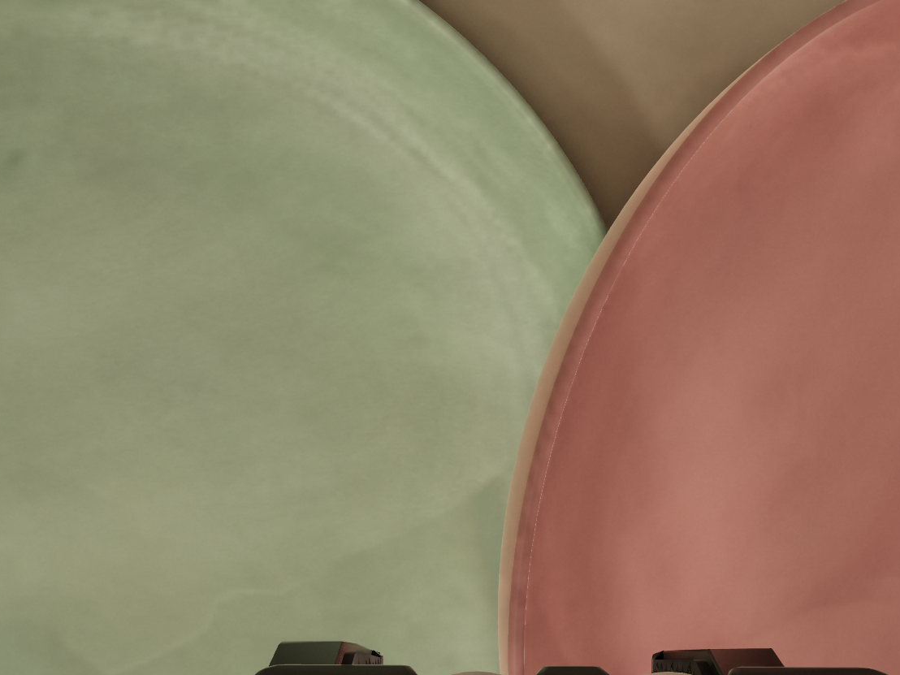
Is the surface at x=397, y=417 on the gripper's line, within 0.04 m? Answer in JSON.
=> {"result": true}
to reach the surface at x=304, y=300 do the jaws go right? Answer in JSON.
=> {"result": false}
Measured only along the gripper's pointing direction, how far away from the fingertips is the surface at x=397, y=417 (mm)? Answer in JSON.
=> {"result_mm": 70}
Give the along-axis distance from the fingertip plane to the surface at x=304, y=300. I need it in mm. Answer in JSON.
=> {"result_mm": 67}
